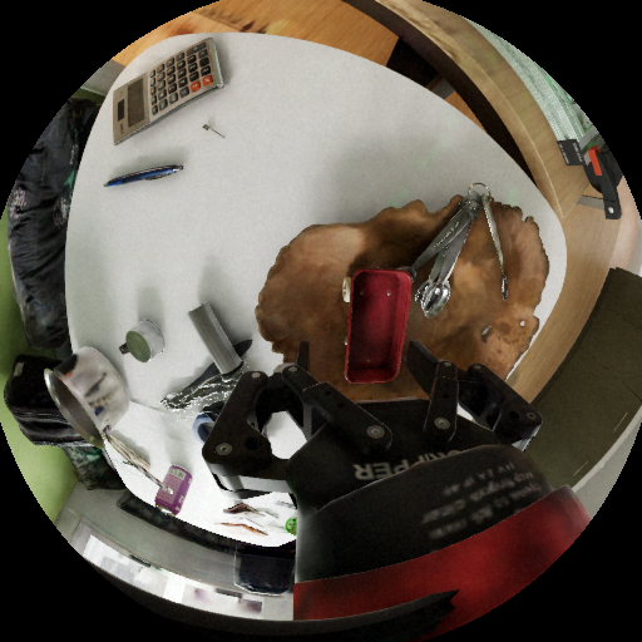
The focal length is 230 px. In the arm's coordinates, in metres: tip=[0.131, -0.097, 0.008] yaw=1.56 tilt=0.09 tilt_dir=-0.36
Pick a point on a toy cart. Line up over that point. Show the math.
Toy cart: pixel (378, 341)
Where the gripper would land: (354, 329)
Offset right in the picture: about 0.023 m
Offset up in the picture: about -0.012 m
Picture right, in the arm's axes = (cos(yaw), sin(yaw)) = (cos(1.56), sin(1.56)) = (0.011, 1.000)
Picture up, in the arm's axes = (-sin(yaw), cos(yaw)) = (-1.000, 0.011)
Move = offset right * picture right + offset up * picture up = 0.023 * (0.011, 1.000) + (-0.012) * (-1.000, 0.011) = (0.012, 0.023) m
Target = tip + move = (0.131, -0.097) + (0.012, 0.023) = (0.143, -0.074) m
Length of the move = sqrt(0.012^2 + 0.023^2) = 0.026 m
Lined up before the move (within 0.02 m)? 0.026 >= 0.02, so no
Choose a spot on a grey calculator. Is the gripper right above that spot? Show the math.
Grey calculator: pixel (208, 87)
Where the gripper would land: (354, 329)
Offset right in the picture: about -0.147 m
Offset up in the picture: about 0.251 m
Picture right, in the arm's axes = (cos(yaw), sin(yaw)) = (cos(1.56), sin(1.56)) = (0.011, 1.000)
Picture up, in the arm's axes = (-sin(yaw), cos(yaw)) = (-1.000, 0.011)
Move = offset right * picture right + offset up * picture up = -0.147 * (0.011, 1.000) + 0.251 * (-1.000, 0.011) = (-0.253, -0.144) m
Target = tip + move = (0.131, -0.097) + (-0.253, -0.144) = (-0.122, -0.241) m
Length of the move = sqrt((-0.253)^2 + (-0.144)^2) = 0.291 m
Lined up (within 0.02 m)? 0.291 >= 0.02, so no
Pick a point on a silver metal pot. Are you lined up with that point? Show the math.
Silver metal pot: pixel (90, 398)
Where the gripper would land: (354, 329)
Offset right in the picture: about -0.378 m
Offset up in the picture: about -0.112 m
Picture right, in the arm's axes = (cos(yaw), sin(yaw)) = (cos(1.56), sin(1.56)) = (0.011, 1.000)
Picture up, in the arm's axes = (-sin(yaw), cos(yaw)) = (-1.000, 0.011)
Move = offset right * picture right + offset up * picture up = -0.378 * (0.011, 1.000) + (-0.112) * (-1.000, 0.011) = (0.108, -0.379) m
Target = tip + move = (0.131, -0.097) + (0.108, -0.379) = (0.239, -0.476) m
Length of the move = sqrt(0.108^2 + (-0.379)^2) = 0.394 m
Lined up (within 0.02 m)? 0.394 >= 0.02, so no
